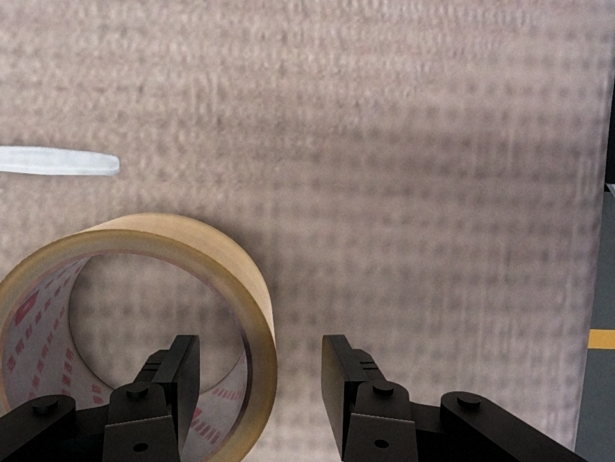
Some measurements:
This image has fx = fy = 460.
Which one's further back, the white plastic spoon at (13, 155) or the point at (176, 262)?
The white plastic spoon at (13, 155).
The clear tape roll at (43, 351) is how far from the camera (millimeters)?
162 millimeters.
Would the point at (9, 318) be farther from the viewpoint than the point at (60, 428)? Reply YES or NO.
YES.
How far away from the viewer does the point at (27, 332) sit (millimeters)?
149 millimeters.
